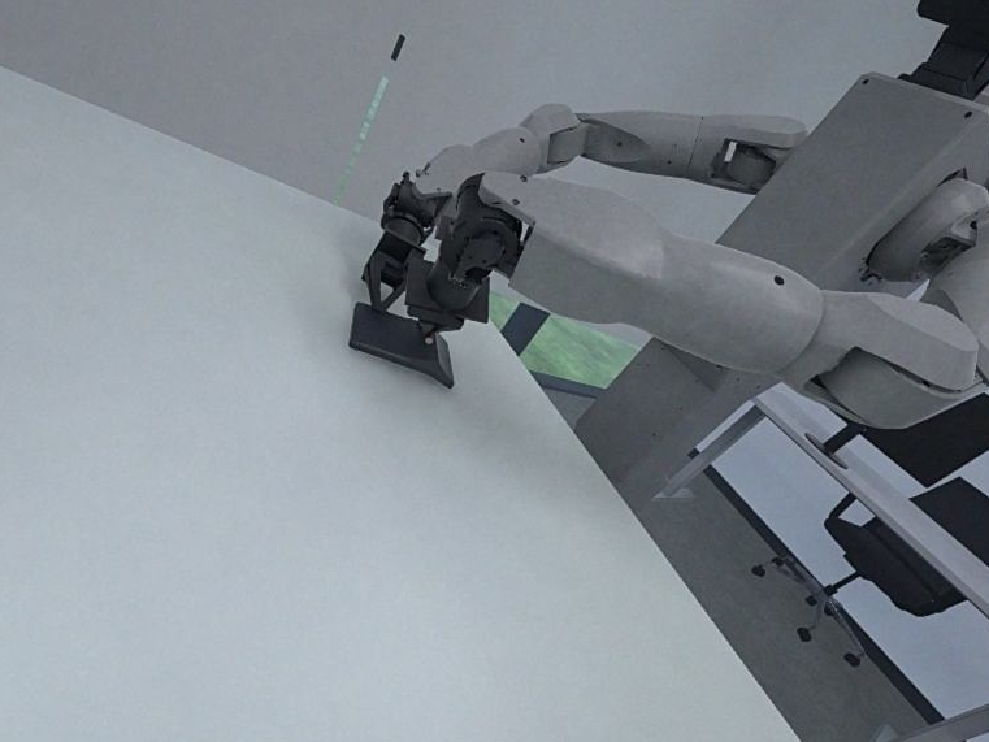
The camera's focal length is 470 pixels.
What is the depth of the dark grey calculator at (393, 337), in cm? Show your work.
Physical size ≈ 15.0 cm
Edges: (352, 320), (450, 361)
Size in the image = sqrt((450 - 352)^2 + (361 - 320)^2) = 106 px
Depth = focal length * physical size / size in the image = 470 * 15.0 / 106 = 66.5 cm
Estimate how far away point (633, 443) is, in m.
1.001
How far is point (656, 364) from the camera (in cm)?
97.9
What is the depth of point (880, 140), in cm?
68.7
